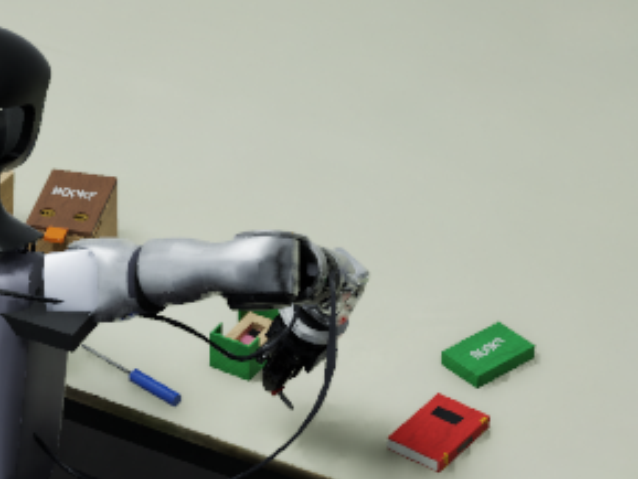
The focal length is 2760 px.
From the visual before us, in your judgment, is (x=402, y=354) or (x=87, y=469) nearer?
(x=402, y=354)

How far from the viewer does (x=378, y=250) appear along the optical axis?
318.2 centimetres

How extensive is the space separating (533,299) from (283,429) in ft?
1.22

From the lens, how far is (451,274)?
314.7 centimetres

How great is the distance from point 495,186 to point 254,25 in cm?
46.9

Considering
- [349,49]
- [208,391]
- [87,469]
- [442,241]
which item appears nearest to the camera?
[208,391]

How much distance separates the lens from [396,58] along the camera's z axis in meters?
3.54

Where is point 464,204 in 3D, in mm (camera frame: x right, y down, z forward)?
(172, -42, 3267)

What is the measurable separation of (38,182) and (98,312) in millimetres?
682

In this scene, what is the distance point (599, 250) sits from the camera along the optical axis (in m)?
3.20

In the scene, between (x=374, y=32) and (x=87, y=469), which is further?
(x=87, y=469)

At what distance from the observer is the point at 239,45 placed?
3.55m

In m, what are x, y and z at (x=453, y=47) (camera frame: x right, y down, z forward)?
(0.174, -0.248, 3.566)

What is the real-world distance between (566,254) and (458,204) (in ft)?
0.51

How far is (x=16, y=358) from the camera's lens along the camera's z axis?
2.63 m

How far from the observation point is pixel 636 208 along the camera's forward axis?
10.731 feet

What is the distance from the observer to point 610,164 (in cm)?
334.8

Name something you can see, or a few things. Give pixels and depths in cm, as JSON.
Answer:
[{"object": "red book", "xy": [429, 429], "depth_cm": 288.7}, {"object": "box lid", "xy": [475, 365], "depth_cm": 297.7}]
